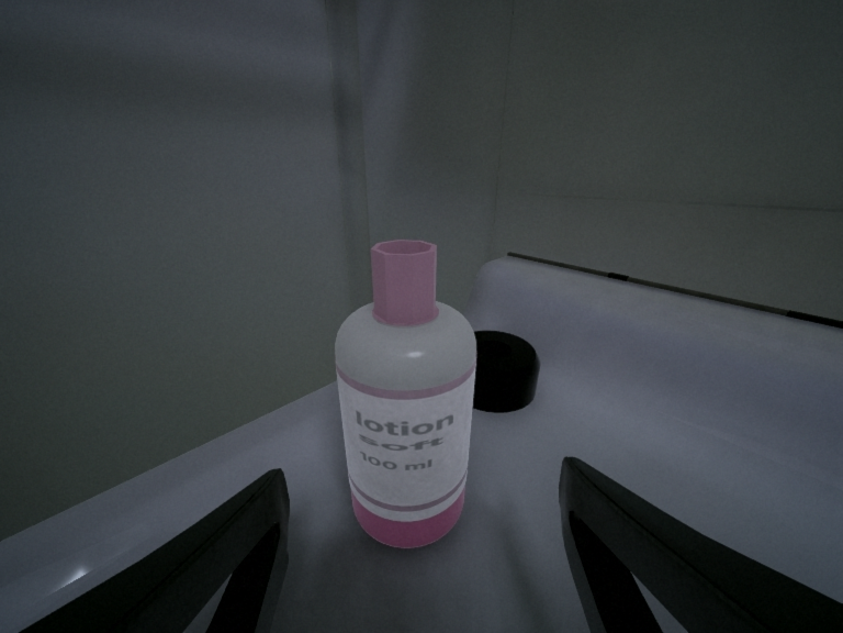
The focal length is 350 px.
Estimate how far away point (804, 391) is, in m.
0.151
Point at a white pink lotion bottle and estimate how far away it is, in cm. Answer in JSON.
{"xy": [389, 420], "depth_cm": 9.5}
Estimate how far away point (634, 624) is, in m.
0.068
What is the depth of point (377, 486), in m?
0.108
